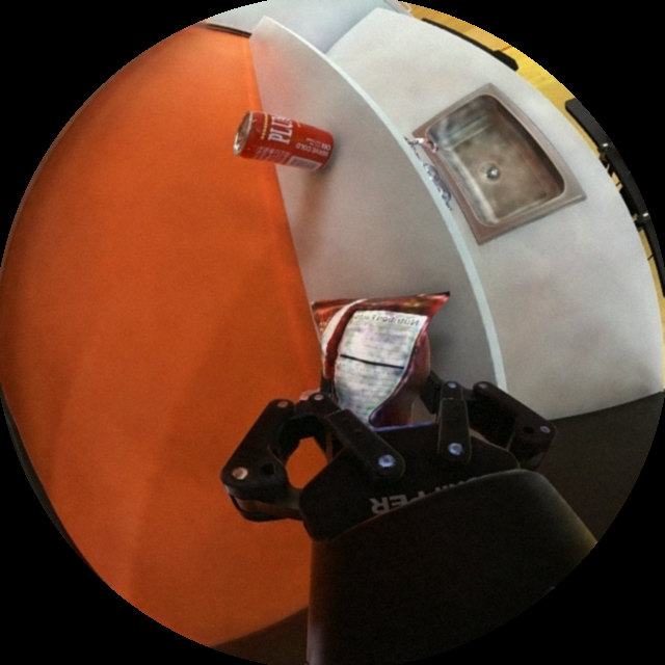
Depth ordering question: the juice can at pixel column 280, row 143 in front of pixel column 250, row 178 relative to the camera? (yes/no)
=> yes
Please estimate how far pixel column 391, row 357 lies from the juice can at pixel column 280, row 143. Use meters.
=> 0.23 meters
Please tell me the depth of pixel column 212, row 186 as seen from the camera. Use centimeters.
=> 25 centimeters
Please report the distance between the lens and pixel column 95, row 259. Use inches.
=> 6 inches
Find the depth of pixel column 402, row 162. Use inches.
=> 6 inches
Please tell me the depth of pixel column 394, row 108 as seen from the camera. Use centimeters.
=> 58 centimeters
